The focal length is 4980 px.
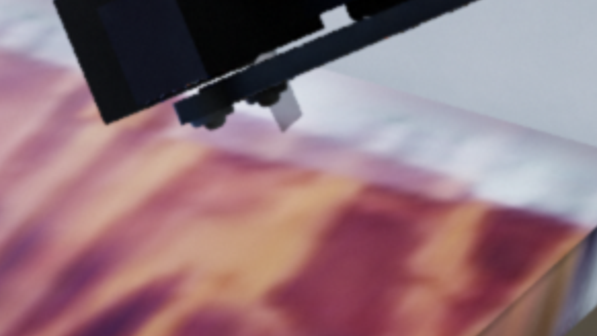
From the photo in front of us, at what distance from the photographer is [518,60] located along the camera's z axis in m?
0.919

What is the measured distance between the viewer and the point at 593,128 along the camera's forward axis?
917 millimetres

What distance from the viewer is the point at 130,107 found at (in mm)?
536

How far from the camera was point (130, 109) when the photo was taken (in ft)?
1.758

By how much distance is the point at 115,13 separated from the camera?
1.682 ft

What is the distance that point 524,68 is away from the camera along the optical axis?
0.919 meters
